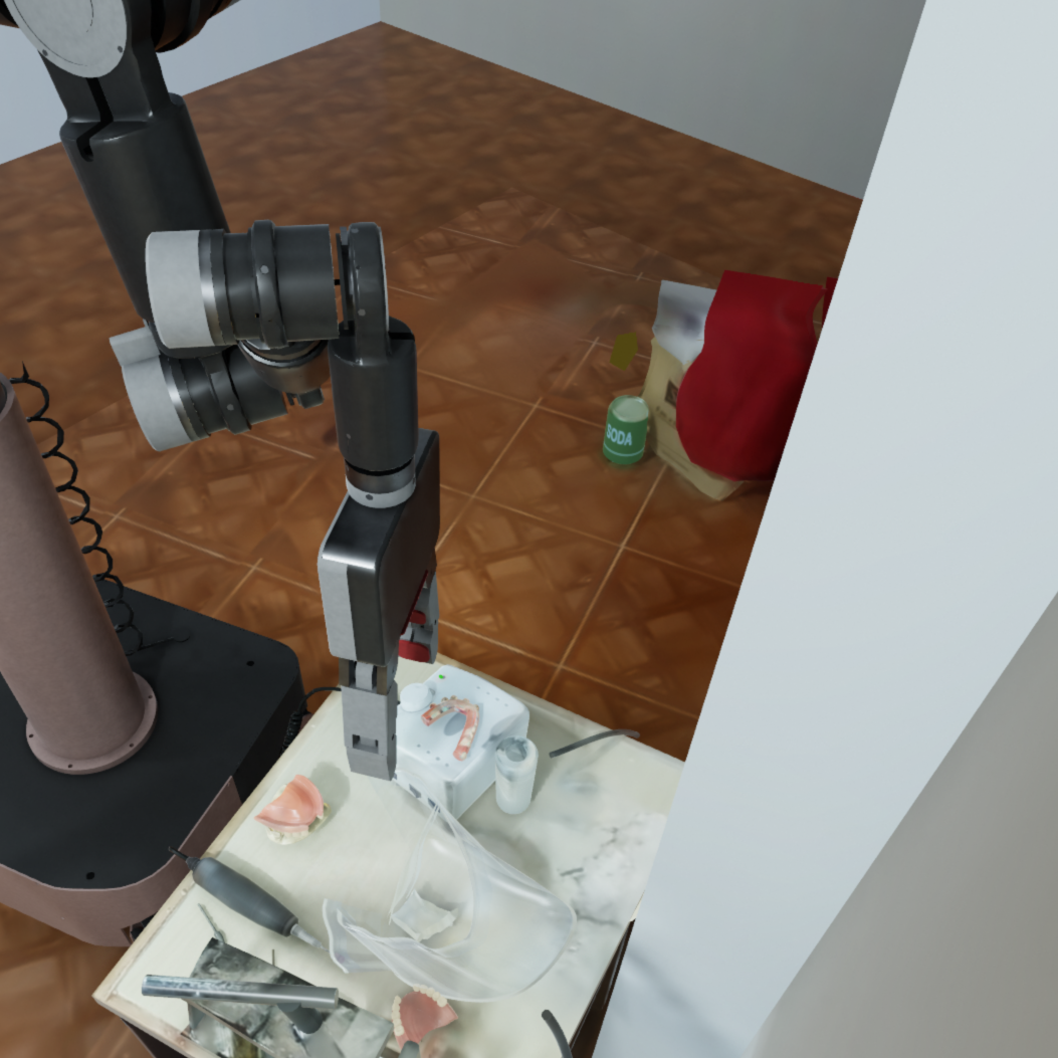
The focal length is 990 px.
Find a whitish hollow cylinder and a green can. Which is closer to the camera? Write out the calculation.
Whitish hollow cylinder: at (516, 758), depth ≈ 94.9 cm
Green can: at (621, 411), depth ≈ 221.9 cm
Depths: 94.9 < 221.9
Answer: whitish hollow cylinder
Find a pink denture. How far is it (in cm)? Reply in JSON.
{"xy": [434, 1007], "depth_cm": 84.5}
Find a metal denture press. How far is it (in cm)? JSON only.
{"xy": [243, 1024], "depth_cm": 72.3}
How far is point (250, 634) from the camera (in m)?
1.64
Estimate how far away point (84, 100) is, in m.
0.62
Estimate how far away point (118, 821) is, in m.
1.41
